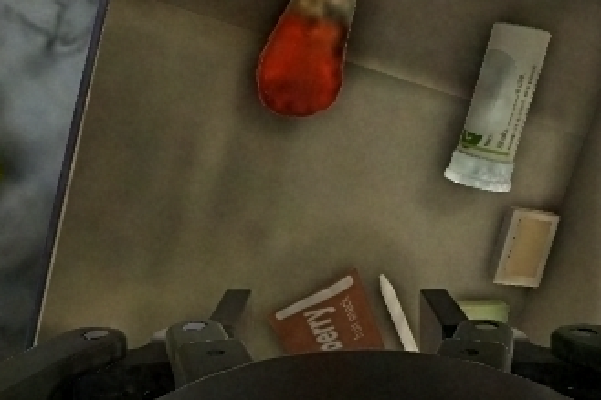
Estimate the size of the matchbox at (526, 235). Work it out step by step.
Real span ≈ 4.5 cm
Edges: (512, 284), (534, 210)
Span in the image = √((534 - 512)² + (284 - 210)²) = 77 px
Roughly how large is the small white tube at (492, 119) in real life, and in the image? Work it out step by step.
Real span ≈ 8.1 cm
Edges: (475, 187), (518, 24)
Span in the image = √((518 - 475)² + (187 - 24)²) = 169 px
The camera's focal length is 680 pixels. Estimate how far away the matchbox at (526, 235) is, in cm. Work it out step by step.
Distance from the camera = focal length · real span / span in the image = 680 · 4.5 / 77 = 39.7 cm
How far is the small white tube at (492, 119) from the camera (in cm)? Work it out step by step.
Distance from the camera = focal length · real span / span in the image = 680 · 8.1 / 169 = 32.6 cm
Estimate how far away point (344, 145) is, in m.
0.342
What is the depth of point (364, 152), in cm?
34.7
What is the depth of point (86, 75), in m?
0.189
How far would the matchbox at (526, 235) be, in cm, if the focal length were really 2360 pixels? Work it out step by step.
Distance from the camera = focal length · real span / span in the image = 2360 · 4.5 / 77 = 137.9 cm
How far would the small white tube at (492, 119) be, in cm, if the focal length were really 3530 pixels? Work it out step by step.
Distance from the camera = focal length · real span / span in the image = 3530 · 8.1 / 169 = 169.2 cm
